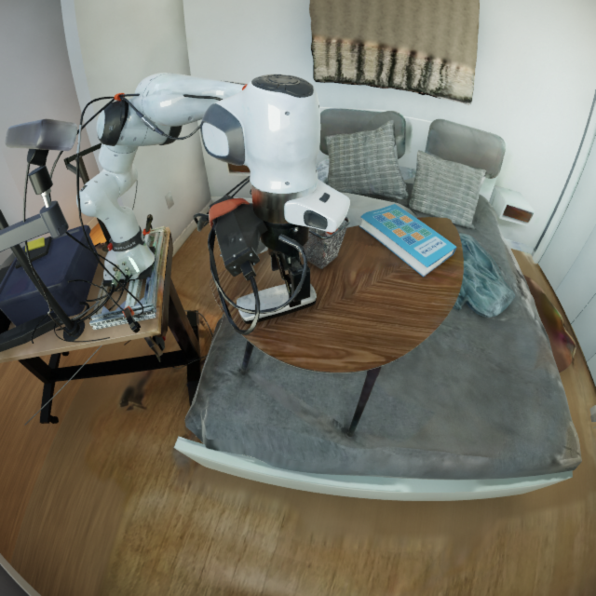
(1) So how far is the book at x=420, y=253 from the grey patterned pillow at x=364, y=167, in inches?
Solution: Roughly 47.6 in
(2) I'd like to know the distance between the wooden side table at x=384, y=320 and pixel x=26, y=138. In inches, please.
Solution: Roughly 25.6 in
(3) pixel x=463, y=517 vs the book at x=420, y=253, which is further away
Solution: Pixel x=463, y=517
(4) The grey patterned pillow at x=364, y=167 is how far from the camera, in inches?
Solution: Roughly 65.3 in
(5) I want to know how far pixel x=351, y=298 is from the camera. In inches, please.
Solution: Roughly 24.7 in
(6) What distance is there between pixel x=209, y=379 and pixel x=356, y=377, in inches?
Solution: Roughly 21.6 in
